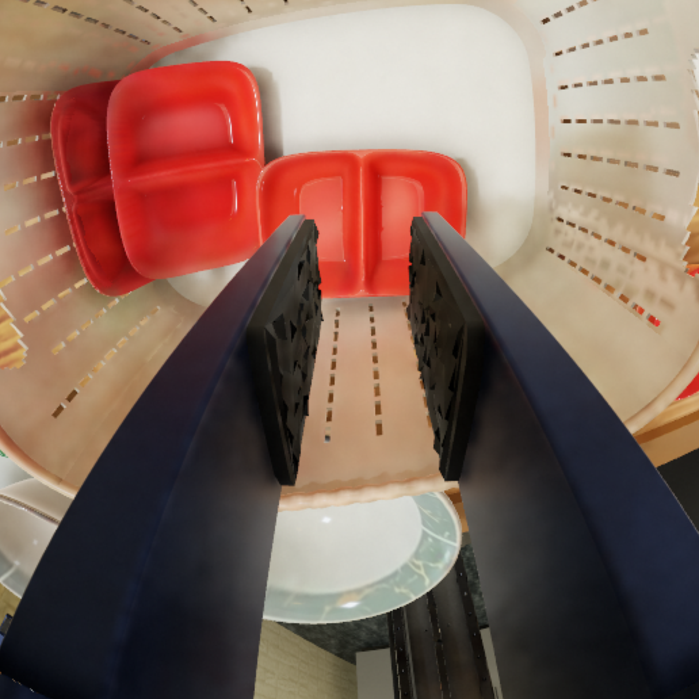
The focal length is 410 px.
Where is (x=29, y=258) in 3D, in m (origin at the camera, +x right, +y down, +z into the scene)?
(-0.117, -0.033, 0.113)

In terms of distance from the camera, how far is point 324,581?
9.34 inches

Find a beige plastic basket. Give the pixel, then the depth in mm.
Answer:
[463, 79], 142 mm

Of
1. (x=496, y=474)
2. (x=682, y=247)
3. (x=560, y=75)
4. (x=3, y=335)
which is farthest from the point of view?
(x=3, y=335)

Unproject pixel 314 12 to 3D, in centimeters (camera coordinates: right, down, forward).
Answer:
(-1.7, -13.9, 12.7)

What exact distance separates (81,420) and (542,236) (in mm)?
207

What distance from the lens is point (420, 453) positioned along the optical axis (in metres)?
0.11

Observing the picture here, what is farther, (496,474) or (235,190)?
(235,190)

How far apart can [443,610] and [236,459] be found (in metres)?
0.73

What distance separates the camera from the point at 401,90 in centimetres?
14.6

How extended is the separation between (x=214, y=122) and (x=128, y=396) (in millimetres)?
117

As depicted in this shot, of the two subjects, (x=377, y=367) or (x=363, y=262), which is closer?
(x=377, y=367)

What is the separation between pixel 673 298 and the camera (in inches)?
3.76

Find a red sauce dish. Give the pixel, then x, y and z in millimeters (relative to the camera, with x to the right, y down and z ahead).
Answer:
[188, 178], at (-68, -71, 150)

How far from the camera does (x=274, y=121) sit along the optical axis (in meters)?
0.15

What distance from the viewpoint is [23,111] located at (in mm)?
95

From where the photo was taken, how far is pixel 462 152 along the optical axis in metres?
0.16

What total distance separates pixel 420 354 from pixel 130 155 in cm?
14.4

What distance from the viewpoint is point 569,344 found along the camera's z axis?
0.427ft
